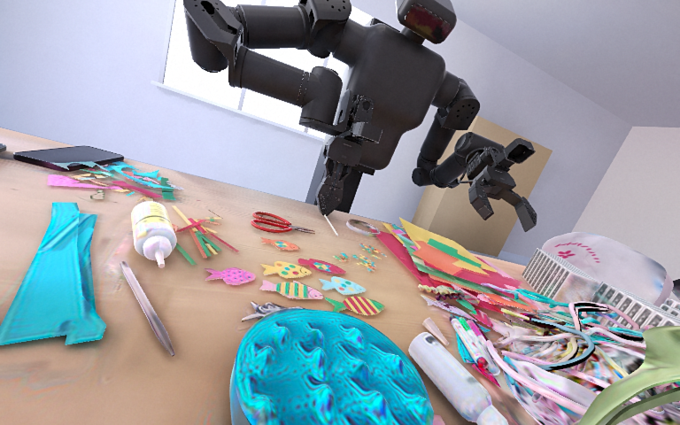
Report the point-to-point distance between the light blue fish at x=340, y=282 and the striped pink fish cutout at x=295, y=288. 2.9 inches
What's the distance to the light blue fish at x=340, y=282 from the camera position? 15.0 inches
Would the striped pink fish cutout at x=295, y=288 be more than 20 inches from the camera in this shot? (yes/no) no
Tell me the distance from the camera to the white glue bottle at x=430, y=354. 10.2 inches
